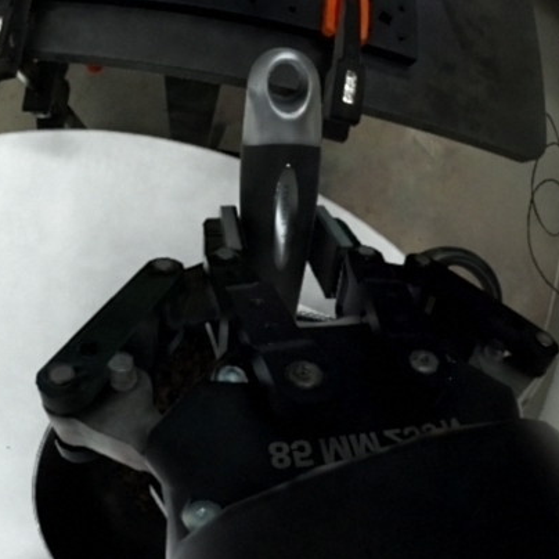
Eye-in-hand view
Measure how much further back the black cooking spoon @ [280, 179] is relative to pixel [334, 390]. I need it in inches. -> ~2.6 inches.
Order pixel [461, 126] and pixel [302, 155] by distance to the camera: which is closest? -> Pixel [302, 155].
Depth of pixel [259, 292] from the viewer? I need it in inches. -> ~4.1 inches.
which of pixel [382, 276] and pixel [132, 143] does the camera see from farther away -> Pixel [132, 143].
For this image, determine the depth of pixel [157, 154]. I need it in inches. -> ~11.2 inches.
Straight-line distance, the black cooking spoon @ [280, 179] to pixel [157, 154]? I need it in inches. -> ~7.0 inches.
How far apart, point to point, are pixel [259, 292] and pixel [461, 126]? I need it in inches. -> ~9.5 inches.
